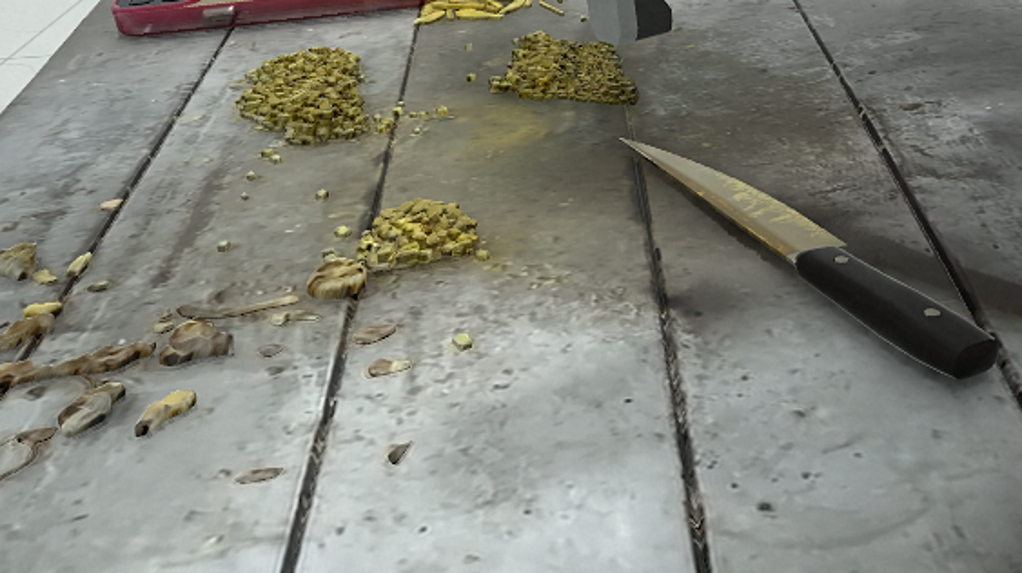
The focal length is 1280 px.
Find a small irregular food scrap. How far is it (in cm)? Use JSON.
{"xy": [102, 403], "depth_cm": 34.1}
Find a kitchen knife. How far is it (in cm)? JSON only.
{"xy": [794, 236], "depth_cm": 39.2}
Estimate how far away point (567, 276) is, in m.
0.391
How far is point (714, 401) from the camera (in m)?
0.331
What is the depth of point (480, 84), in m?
0.535
